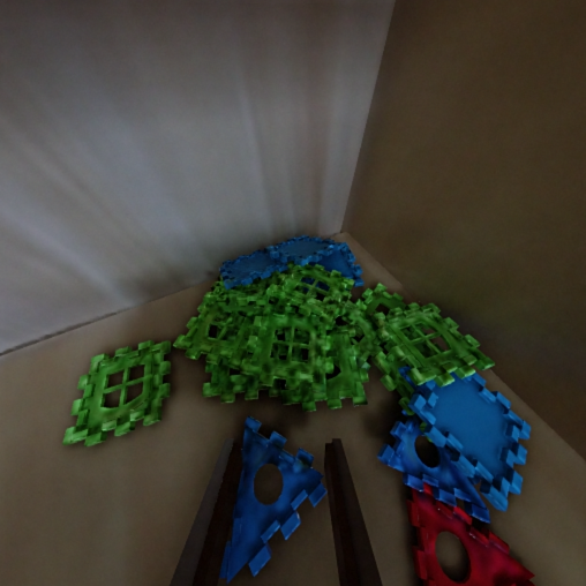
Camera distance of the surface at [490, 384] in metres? Roughly 0.125 m
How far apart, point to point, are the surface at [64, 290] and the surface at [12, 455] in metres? Roughly 0.094 m
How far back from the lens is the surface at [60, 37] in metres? Roughly 0.069 m
